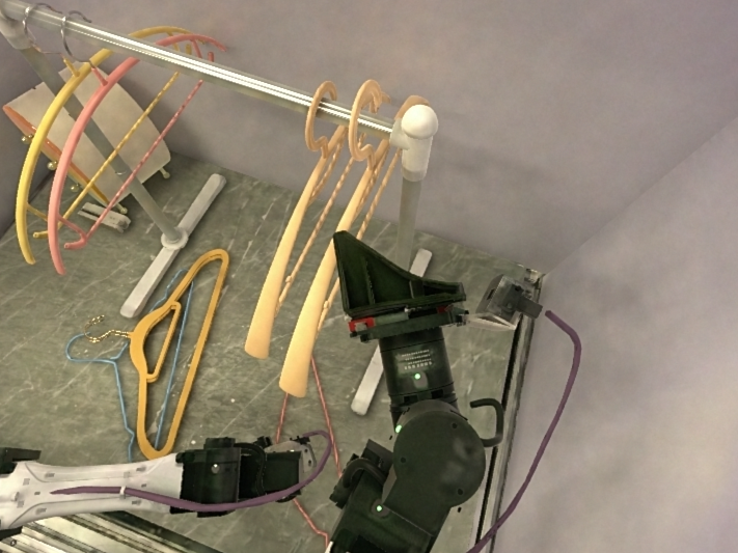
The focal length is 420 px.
Q: So which is further, the spot at pixel 463,499 or the clothes rack at 239,77?
A: The clothes rack at 239,77, by depth.
Q: Say whether the pink hanger at 56,195 is located less than 1000 millimeters from the camera that shot this. Reply YES or NO.
A: YES.
Q: distance from camera to the tan hanger at 308,329?
A: 386 millimeters from the camera.
Q: How far apart, point to point, are the mustard yellow hanger at 137,344 and the clothes rack at 239,77?
A: That's roughly 620 millimeters.
Q: Is the spot at pixel 276,188 or is the mustard yellow hanger at 137,344 the farther one from the camera?
A: The spot at pixel 276,188 is more distant.
Q: how far is the pink hanger at 56,195 from the spot at pixel 276,188 in real life
A: That's roughly 547 millimeters.
Q: Need the farther of the spot at pixel 198,282 and the spot at pixel 307,455 from the camera.
A: I think the spot at pixel 198,282.
Q: What distance is there between the tan hanger at 308,329 and the spot at pixel 247,293?
A: It's about 540 millimeters.
